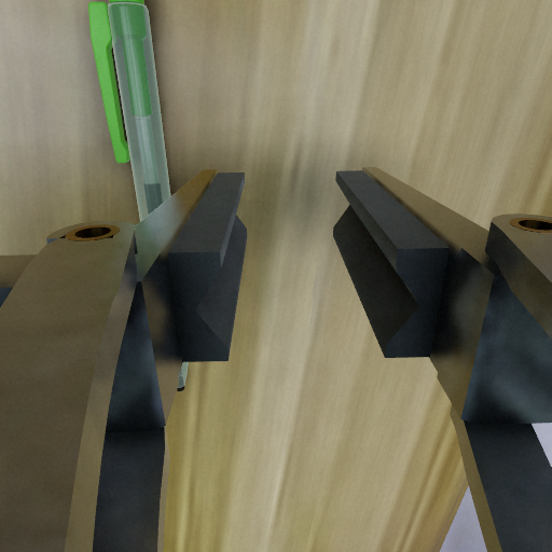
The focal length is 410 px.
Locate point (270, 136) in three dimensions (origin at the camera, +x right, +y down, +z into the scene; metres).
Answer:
(-0.002, -0.048, 0.141)

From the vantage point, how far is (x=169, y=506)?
0.199 m

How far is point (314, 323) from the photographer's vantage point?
0.178 meters

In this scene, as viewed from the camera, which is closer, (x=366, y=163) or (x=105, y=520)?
(x=105, y=520)

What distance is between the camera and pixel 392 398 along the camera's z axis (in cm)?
21.2

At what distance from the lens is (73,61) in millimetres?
117

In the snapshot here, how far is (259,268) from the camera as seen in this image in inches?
6.31

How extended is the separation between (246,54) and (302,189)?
4.8cm

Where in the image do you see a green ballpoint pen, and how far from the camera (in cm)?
(132, 67), 11.2 cm

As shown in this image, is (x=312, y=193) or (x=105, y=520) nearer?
(x=105, y=520)

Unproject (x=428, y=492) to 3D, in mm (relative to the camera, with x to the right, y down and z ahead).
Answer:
(96, 136, 255)

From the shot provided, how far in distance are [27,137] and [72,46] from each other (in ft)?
0.097

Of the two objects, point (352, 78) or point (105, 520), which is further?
point (352, 78)

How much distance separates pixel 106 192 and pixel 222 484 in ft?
0.496

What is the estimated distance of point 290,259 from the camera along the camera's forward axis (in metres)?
0.162

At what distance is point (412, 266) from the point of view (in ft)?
0.197

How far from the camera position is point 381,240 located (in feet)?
0.223

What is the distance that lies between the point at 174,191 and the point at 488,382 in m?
0.115
